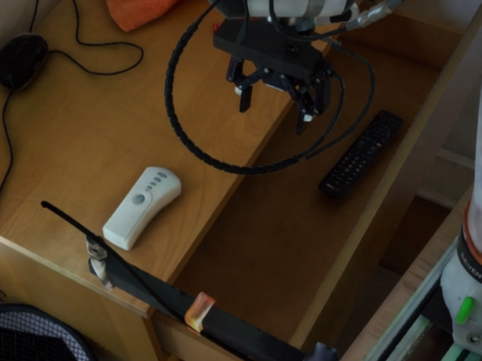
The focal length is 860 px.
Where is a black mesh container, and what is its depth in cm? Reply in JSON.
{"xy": [75, 334], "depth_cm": 146.1}
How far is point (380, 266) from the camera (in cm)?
200.3
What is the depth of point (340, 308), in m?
1.296
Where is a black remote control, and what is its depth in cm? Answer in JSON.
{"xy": [346, 169], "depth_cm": 148.5}
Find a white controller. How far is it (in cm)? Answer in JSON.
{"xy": [151, 184], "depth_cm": 124.5}
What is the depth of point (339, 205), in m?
1.479
